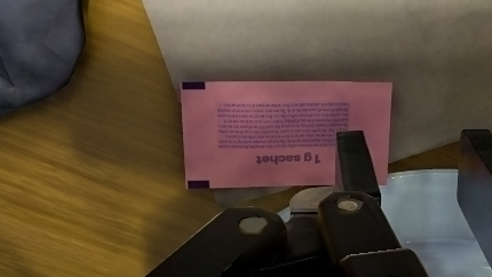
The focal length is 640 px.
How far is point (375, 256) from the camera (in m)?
0.099
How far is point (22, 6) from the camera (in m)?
0.160
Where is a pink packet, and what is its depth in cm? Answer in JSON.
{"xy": [283, 141], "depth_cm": 19.3}
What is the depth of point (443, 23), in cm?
18.3
